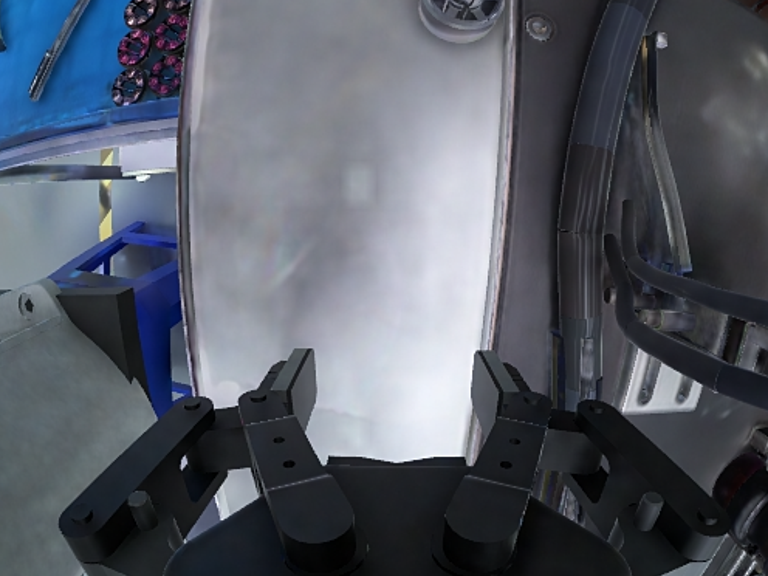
Question: To center the gripper's aim on the grey stator core at (456, 28), which vertical direction in the camera picture?
Answer: Up

Question: To center the gripper's aim on the surface at (226, 163), which vertical direction in the camera picture?
Answer: Up

Question: To center the gripper's aim on the surface at (437, 181), which vertical direction in the camera picture?
Answer: Up

Question: Side offset from my fingertips to the grey stator core at (456, 28)? I need it in cm.
Answer: Right by 2.6 centimeters

